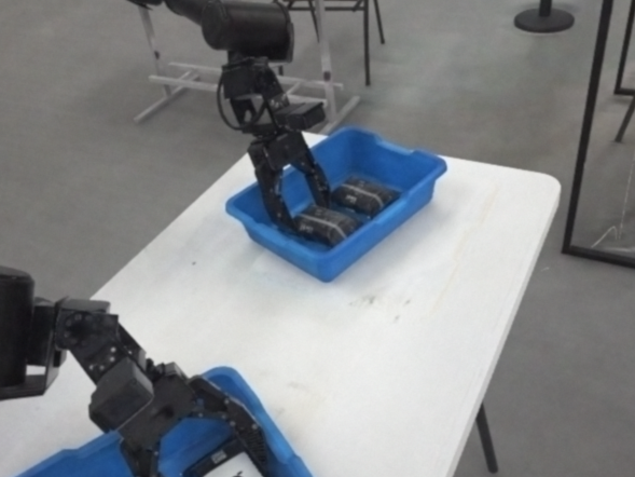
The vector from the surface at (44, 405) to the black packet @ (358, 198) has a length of 57.0 cm.
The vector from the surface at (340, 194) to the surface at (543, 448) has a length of 88.9 cm.
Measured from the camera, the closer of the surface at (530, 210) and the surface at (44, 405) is the surface at (44, 405).
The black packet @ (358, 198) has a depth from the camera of 106.4 cm.
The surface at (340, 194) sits 108.7 cm from the camera.
